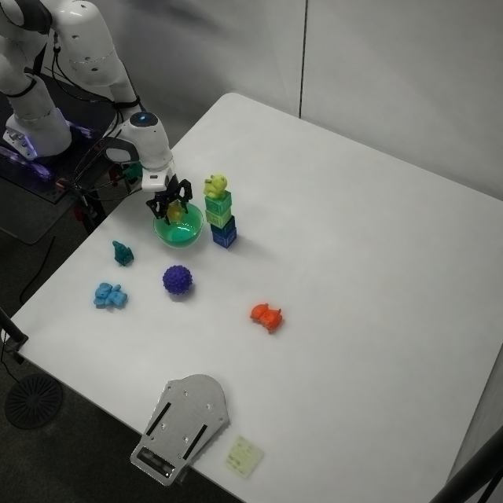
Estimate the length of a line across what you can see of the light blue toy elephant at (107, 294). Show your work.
Real size ~ 9.1 cm
Endpoints: (95, 293), (127, 296)
Size in the image = sqrt((127 - 95)**2 + (296 - 293)**2) = 32 px
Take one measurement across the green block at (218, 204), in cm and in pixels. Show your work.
Real size ~ 7.4 cm
Endpoints: (206, 208), (231, 201)
Size in the image = sqrt((231 - 206)**2 + (208 - 201)**2) = 26 px
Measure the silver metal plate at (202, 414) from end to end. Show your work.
Real size ~ 27.9 cm
Endpoints: (147, 474), (213, 378)
Size in the image = sqrt((213 - 147)**2 + (474 - 378)**2) = 116 px
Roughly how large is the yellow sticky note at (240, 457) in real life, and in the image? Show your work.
Real size ~ 7.7 cm
Endpoints: (232, 469), (251, 443)
Size in the image = sqrt((251 - 232)**2 + (469 - 443)**2) = 32 px
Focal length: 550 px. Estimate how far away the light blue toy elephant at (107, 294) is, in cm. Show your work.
Distance from the camera = focal length * real size / size in the image = 550 * 9.1 / 32 = 156.4 cm
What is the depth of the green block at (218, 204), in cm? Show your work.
Distance from the camera = focal length * real size / size in the image = 550 * 7.4 / 26 = 156.5 cm
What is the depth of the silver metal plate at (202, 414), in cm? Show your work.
Distance from the camera = focal length * real size / size in the image = 550 * 27.9 / 116 = 132.3 cm
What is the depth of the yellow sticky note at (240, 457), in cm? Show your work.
Distance from the camera = focal length * real size / size in the image = 550 * 7.7 / 32 = 132.3 cm
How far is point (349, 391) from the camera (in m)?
1.45
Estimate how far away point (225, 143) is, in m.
1.96
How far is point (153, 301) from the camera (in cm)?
160.8
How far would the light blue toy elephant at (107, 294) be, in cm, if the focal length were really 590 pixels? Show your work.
Distance from the camera = focal length * real size / size in the image = 590 * 9.1 / 32 = 167.8 cm
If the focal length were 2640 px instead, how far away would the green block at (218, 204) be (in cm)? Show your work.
Distance from the camera = focal length * real size / size in the image = 2640 * 7.4 / 26 = 751.4 cm
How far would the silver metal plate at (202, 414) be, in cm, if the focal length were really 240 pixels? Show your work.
Distance from the camera = focal length * real size / size in the image = 240 * 27.9 / 116 = 57.7 cm
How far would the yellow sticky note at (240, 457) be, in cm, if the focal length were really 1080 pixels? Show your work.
Distance from the camera = focal length * real size / size in the image = 1080 * 7.7 / 32 = 259.9 cm
